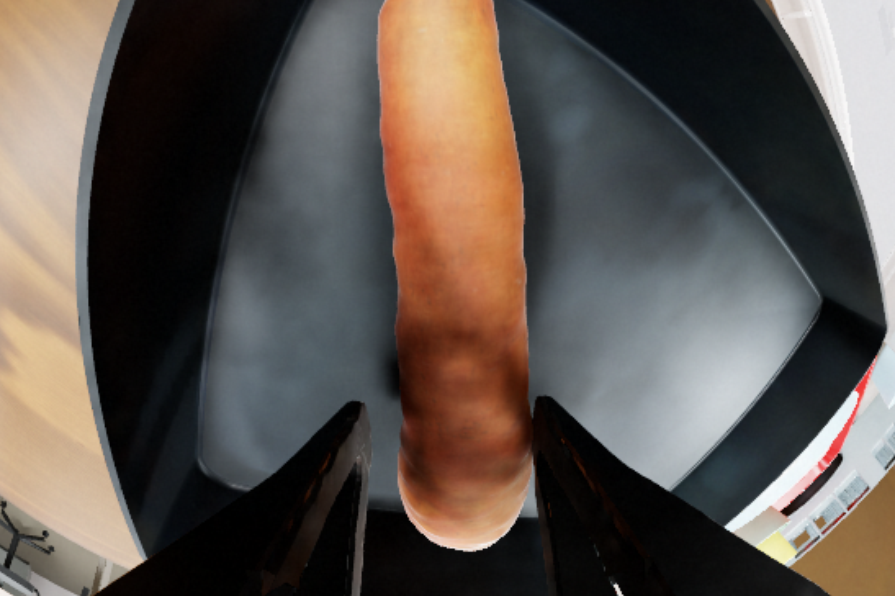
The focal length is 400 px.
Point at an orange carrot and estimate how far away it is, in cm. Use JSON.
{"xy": [444, 442], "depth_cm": 8.0}
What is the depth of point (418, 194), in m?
0.060
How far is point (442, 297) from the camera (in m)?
0.066
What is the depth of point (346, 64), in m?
0.064
